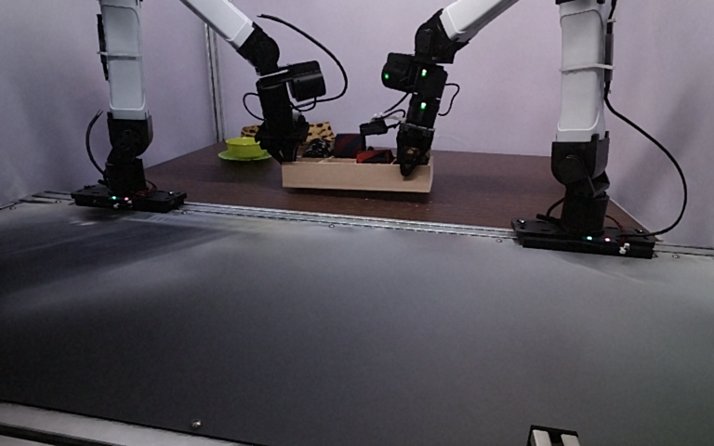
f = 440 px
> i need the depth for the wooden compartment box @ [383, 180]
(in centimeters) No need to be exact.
89
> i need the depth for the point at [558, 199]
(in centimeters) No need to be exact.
95
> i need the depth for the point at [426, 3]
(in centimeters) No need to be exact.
134
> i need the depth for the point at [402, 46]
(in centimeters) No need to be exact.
140
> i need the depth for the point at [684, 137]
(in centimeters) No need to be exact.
83
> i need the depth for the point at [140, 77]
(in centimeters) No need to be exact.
76
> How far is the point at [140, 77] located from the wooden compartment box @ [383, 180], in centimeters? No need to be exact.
47
